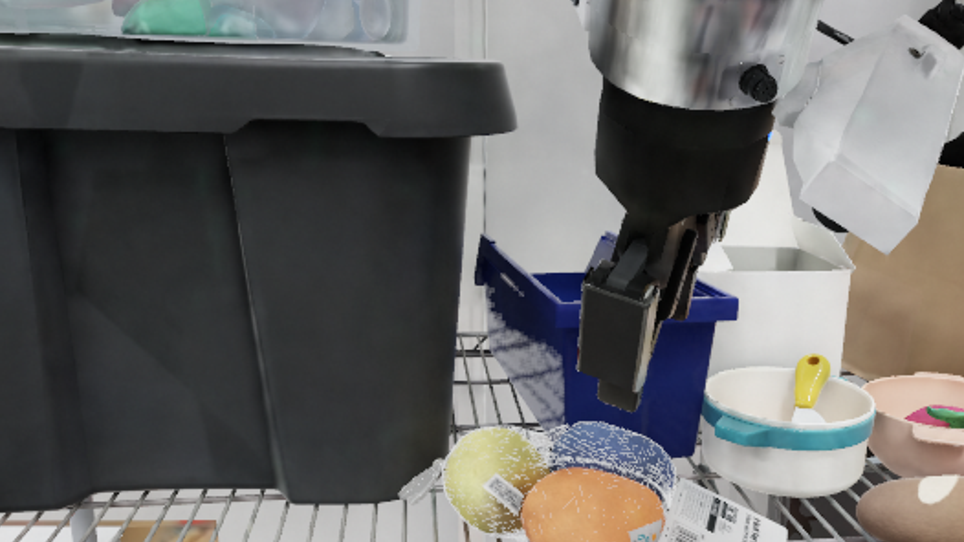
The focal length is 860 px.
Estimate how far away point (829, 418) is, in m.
0.691
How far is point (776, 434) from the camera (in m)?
0.593
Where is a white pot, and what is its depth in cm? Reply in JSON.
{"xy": [744, 425], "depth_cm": 59.9}
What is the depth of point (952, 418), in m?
0.602
